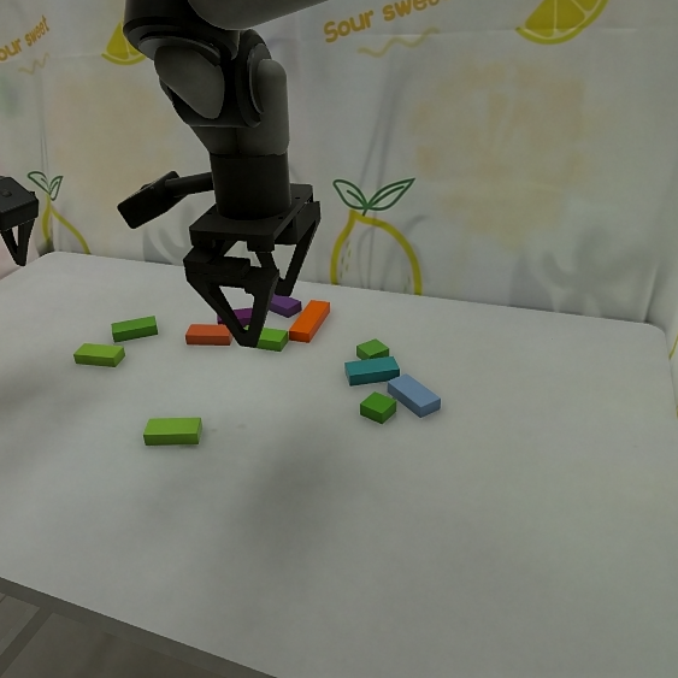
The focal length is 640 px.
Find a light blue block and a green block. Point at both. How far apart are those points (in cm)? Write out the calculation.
Light blue block: pixel (422, 402), depth ≈ 67.2 cm
Green block: pixel (148, 324), depth ≈ 85.4 cm
Offset in the image plane ≈ 33.9 cm
Depth offset = 85.4 - 67.2 = 18.2 cm
Straight-line distance = √(offset in the image plane² + depth offset²) = √(33.9² + 18.2²) = 38.5 cm
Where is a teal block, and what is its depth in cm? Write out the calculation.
Position in the image: (354, 376)
Opposite edges: (345, 374), (399, 367)
Apparent size = √((399 - 345)² + (374 - 367)²) = 54 px
Physical size ≈ 6.2 cm
Depth = focal length × physical size / apparent size = 640 × 6.2 / 54 = 73.5 cm
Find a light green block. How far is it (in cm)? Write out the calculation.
Position in the image: (165, 428)
Opposite edges: (144, 432), (202, 430)
Apparent size = √((202 - 144)² + (432 - 430)²) = 58 px
Physical size ≈ 5.8 cm
Depth = focal length × physical size / apparent size = 640 × 5.8 / 58 = 64.0 cm
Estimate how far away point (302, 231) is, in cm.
50.4
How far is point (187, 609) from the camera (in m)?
0.491
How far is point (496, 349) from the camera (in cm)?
77.8
